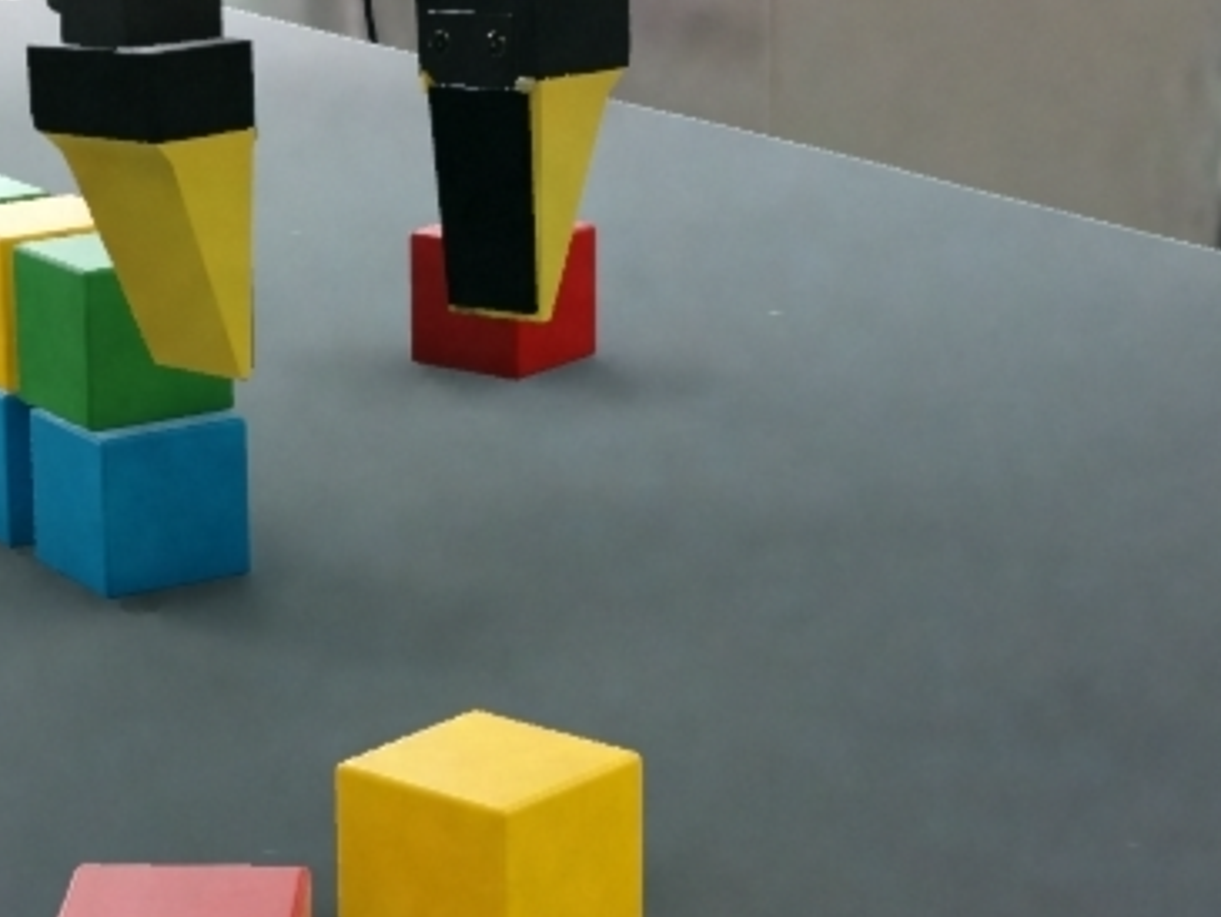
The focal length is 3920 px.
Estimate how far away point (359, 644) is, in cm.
67.8
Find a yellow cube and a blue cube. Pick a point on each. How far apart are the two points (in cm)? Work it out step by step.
Yellow cube: pixel (523, 865), depth: about 51.6 cm
Blue cube: pixel (148, 540), depth: about 70.7 cm
Offset in the image plane: about 6.6 cm
Depth offset = 70.7 - 51.6 = 19.1 cm
Total distance = sqrt(offset in the image plane^2 + depth offset^2) = sqrt(6.6^2 + 19.1^2) = 20.2 cm
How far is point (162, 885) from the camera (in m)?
0.490
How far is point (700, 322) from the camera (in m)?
0.900
